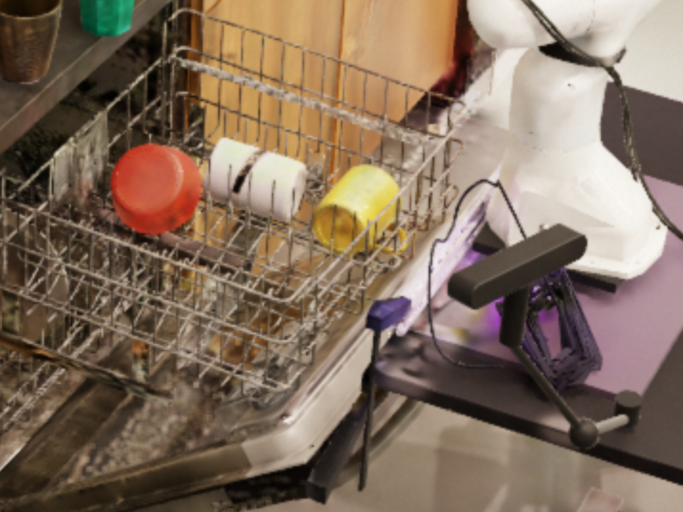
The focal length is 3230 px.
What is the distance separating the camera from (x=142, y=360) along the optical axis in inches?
158.43

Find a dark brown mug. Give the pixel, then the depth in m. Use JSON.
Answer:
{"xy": [20, 37], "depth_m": 3.963}

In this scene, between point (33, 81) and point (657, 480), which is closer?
point (33, 81)

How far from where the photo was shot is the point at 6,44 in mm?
3976

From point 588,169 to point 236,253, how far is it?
57.8 centimetres

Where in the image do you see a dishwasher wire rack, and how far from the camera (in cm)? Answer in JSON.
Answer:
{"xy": [87, 148], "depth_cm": 424.5}

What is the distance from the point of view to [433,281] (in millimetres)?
3867

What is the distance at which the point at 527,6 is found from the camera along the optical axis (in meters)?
3.707

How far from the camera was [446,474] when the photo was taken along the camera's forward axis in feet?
15.734

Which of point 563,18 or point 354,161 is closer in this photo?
point 563,18

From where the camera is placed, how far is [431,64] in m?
5.370

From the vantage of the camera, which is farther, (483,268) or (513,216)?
(513,216)

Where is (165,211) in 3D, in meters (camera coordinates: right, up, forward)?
(-0.225, 0.058, 4.140)

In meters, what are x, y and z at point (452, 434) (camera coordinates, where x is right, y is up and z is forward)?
(0.167, -0.270, 4.871)

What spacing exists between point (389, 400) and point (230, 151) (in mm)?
413

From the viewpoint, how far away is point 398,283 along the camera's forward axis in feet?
13.801

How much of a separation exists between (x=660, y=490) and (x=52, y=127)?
1.050 m

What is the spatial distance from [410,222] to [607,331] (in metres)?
0.571

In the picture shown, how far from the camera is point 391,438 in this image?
412.0cm
